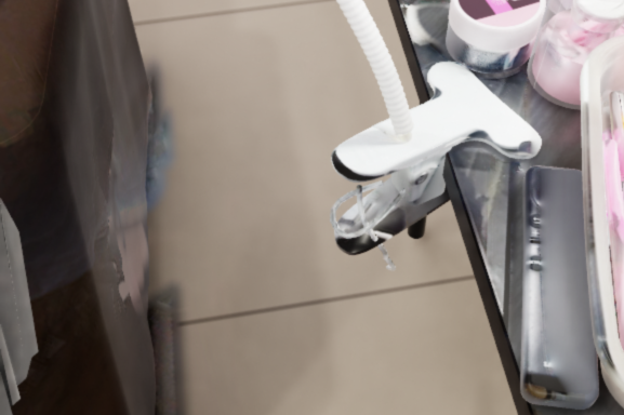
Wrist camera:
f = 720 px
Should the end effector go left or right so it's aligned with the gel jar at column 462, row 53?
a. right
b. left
a
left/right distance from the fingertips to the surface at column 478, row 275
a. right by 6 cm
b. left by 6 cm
a
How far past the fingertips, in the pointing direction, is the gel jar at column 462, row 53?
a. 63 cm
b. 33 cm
b
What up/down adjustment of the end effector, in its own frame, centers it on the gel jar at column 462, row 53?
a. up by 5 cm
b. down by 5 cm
b
